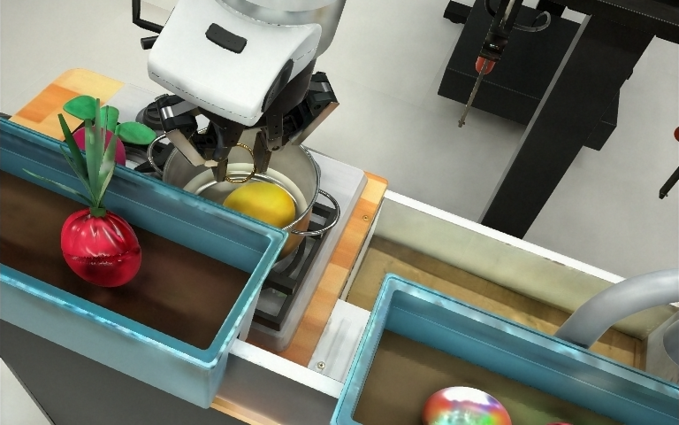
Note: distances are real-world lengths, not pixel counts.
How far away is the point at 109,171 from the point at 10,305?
0.121 m

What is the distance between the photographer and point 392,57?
1.727m

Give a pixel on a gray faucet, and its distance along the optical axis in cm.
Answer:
(602, 318), 33.4 cm

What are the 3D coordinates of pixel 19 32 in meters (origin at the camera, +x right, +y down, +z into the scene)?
(-0.868, -0.489, 1.569)

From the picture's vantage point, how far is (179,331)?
1.168 ft

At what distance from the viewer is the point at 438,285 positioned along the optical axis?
0.661m

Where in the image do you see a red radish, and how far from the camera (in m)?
[95,256], 0.342 m

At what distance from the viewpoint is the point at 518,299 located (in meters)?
0.663

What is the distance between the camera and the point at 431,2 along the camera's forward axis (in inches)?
76.57

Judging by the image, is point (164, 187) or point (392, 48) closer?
point (164, 187)

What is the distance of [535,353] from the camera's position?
344 millimetres

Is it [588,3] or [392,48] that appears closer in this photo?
[588,3]

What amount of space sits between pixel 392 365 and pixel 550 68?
1.358 metres

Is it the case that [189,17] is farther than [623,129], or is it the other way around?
[623,129]

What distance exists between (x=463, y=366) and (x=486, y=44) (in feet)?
1.417

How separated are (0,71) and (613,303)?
5.186 ft

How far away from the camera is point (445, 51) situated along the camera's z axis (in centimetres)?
178.0

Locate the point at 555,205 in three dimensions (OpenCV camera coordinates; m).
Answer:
(0.539, -0.017, 1.440)

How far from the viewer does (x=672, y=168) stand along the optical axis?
158.7cm
